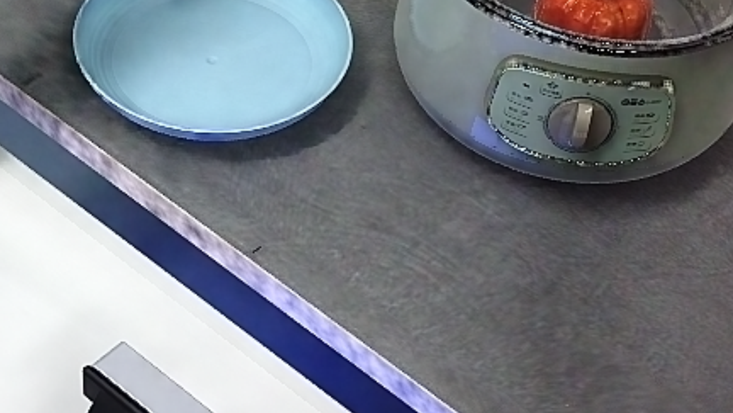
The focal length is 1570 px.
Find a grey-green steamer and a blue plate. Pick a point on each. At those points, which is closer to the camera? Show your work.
Grey-green steamer: at (447, 50), depth ~ 102.6 cm
Blue plate: at (180, 45), depth ~ 113.4 cm
Comparison: 102.6 < 113.4
Closer to the camera: grey-green steamer
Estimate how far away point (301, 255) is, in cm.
102.2
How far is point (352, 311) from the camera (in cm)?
99.3
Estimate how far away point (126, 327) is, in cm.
97.8
